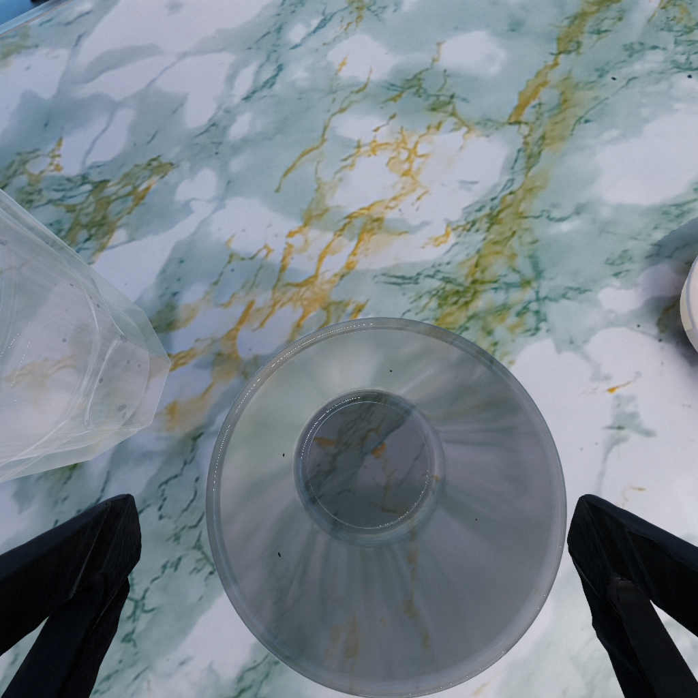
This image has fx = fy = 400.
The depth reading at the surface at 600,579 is 7.1cm.
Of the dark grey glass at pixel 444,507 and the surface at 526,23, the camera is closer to the dark grey glass at pixel 444,507.
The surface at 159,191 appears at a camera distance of 18.3cm.
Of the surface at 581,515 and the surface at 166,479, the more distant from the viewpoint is the surface at 166,479.
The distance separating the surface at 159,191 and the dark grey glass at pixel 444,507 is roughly 18.0cm.
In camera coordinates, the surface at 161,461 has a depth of 15.8cm.
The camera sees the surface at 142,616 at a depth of 14.6cm.
